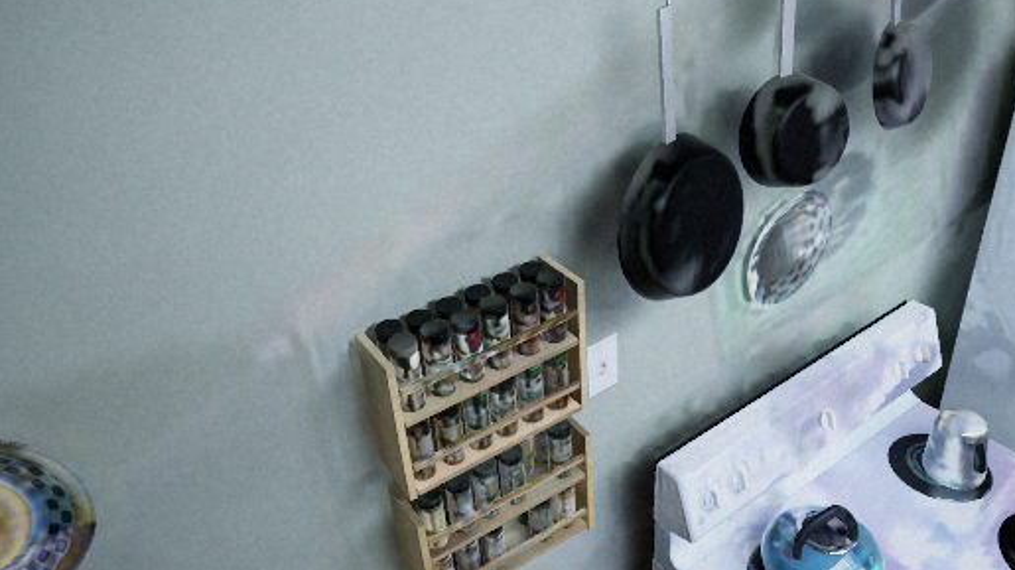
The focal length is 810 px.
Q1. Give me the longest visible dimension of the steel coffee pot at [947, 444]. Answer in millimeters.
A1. Somewhere around 161 millimeters.

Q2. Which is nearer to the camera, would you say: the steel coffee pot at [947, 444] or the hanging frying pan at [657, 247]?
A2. Closer: the hanging frying pan

